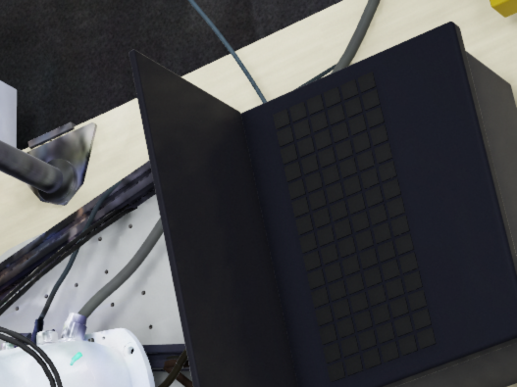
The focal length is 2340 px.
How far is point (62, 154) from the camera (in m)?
2.611
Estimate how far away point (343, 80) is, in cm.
225.1
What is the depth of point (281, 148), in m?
2.274
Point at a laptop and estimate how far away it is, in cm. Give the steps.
Pixel: (317, 229)
Endpoints: (175, 294), (510, 229)
Span in pixels = sqrt((510 - 175)^2 + (294 - 229)^2) = 341 px
True span ≈ 31.6 cm
Distance = focal length * true span / span in pixels = 2340 * 31.6 / 341 = 216.8 cm
